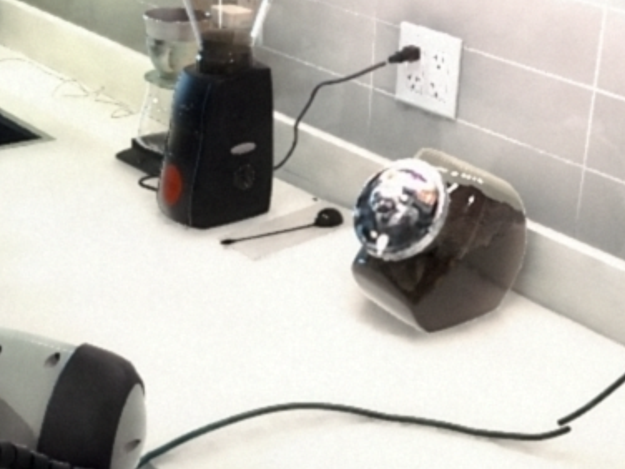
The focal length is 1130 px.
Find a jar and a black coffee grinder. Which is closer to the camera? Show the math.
Jar: pixel (409, 223), depth ≈ 136.1 cm
Black coffee grinder: pixel (231, 160), depth ≈ 163.4 cm
Compare the depths: 136.1 < 163.4
Closer to the camera: jar
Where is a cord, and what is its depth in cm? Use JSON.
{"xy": [526, 436], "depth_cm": 119.8}
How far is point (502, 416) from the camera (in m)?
1.260
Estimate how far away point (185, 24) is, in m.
1.772
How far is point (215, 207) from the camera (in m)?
1.642
